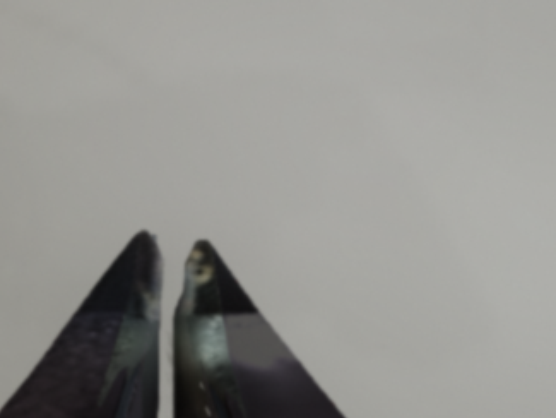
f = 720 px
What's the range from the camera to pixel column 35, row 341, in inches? 7.1
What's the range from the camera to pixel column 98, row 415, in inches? 2.3
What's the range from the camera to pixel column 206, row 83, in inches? 8.6
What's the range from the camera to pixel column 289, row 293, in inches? 7.6
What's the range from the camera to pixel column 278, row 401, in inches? 2.5
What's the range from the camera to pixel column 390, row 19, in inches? 9.2
